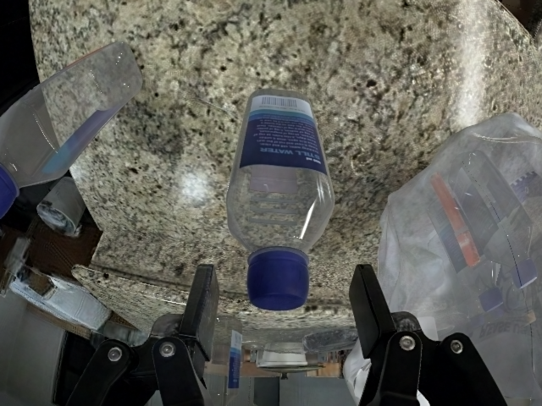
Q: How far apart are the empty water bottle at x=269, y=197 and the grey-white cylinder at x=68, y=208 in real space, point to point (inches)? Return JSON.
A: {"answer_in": 73.7}
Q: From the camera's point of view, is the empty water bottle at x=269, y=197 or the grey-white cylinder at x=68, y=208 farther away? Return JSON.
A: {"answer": "grey-white cylinder"}
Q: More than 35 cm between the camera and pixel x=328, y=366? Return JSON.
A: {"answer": true}
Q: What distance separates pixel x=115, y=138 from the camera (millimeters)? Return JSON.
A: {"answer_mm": 246}
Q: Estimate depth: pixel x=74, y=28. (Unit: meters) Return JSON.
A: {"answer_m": 0.139}
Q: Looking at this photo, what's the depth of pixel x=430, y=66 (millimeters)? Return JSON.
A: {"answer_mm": 174}
